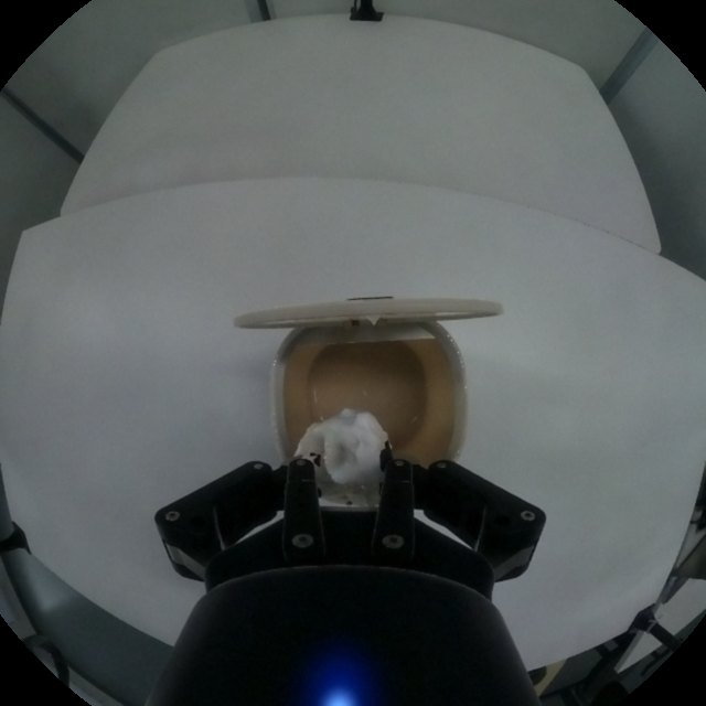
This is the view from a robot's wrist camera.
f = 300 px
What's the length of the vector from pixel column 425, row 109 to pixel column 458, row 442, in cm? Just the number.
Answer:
47.1
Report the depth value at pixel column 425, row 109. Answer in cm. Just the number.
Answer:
35.5
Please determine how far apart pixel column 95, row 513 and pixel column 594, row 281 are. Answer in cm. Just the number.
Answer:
84.9
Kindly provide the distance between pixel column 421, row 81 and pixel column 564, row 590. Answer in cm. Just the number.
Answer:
87.3
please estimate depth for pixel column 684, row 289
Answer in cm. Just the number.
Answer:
31.6
